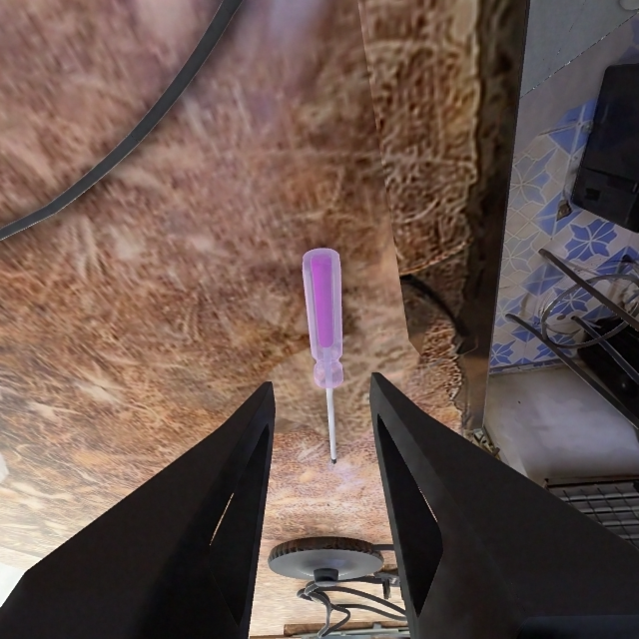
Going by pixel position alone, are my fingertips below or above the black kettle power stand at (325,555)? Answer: above
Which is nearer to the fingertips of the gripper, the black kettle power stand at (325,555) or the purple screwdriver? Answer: purple screwdriver
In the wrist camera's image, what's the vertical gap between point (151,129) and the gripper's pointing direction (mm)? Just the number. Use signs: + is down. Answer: -85
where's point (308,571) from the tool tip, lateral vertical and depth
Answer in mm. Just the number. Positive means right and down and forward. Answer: (-16, 412, 93)
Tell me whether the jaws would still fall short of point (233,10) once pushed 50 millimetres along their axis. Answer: no
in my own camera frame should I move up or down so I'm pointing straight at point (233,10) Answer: up
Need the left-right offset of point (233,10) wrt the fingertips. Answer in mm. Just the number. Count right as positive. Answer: -25
